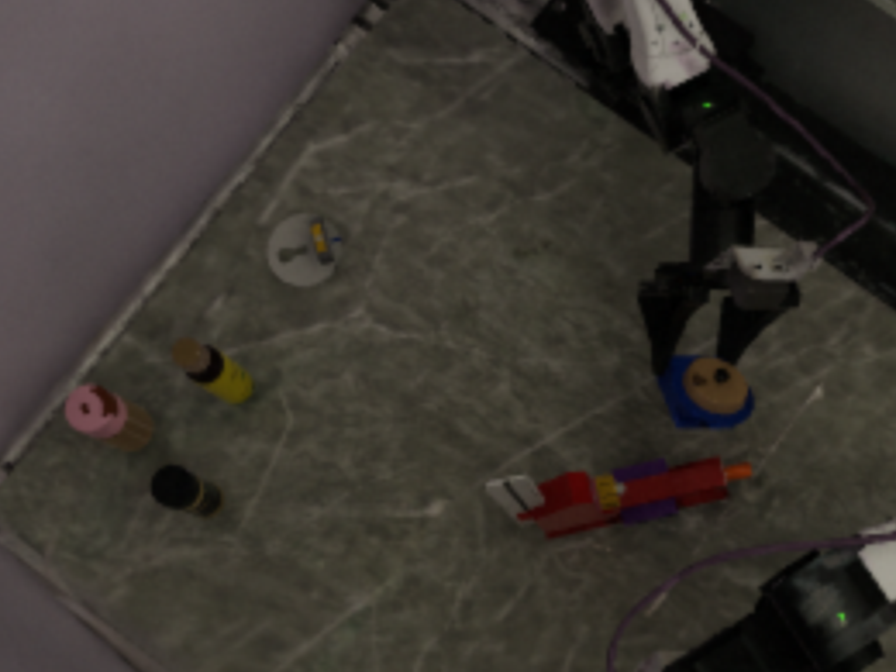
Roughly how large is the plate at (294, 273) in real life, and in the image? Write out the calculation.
Actual size ≈ 7.4 cm
Edge pixels: (279, 275), (330, 224)
Size in pixels = √((330 − 279)² + (275 − 224)²) = 72 px
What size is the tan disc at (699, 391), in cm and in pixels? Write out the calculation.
Actual size ≈ 8.0 cm
Edge pixels: (662, 391), (751, 391)
Size in pixels = 751 − 662 = 89 px
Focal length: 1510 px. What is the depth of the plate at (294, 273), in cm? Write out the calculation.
Depth = focal length × actual size / size in pixels = 1510 × 7.4 / 72 = 155.2 cm
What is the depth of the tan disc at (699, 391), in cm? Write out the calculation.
Depth = focal length × actual size / size in pixels = 1510 × 8.0 / 89 = 135.7 cm
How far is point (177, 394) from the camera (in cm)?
153.6
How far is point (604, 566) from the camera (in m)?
1.484
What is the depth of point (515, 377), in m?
1.518
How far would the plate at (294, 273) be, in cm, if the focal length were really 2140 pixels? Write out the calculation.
Depth = focal length × actual size / size in pixels = 2140 × 7.4 / 72 = 219.9 cm
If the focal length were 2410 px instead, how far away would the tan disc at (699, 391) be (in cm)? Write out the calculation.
Depth = focal length × actual size / size in pixels = 2410 × 8.0 / 89 = 216.6 cm
